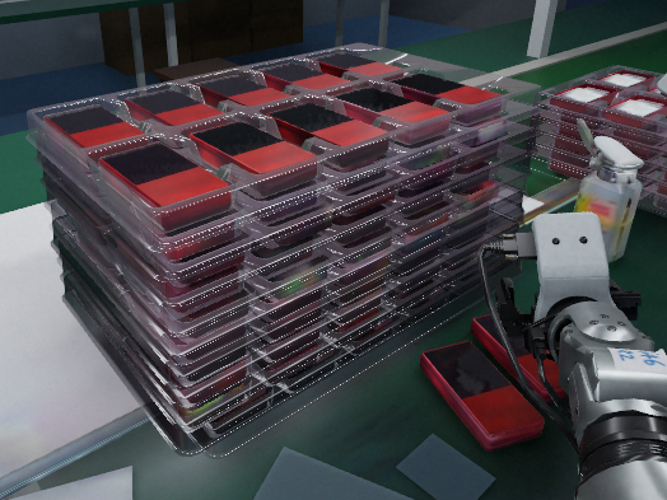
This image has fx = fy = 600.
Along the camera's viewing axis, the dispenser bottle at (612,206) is 0.78 meters out.
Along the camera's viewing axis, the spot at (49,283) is 0.72 meters out.
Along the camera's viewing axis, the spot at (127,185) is 0.44 meters out.
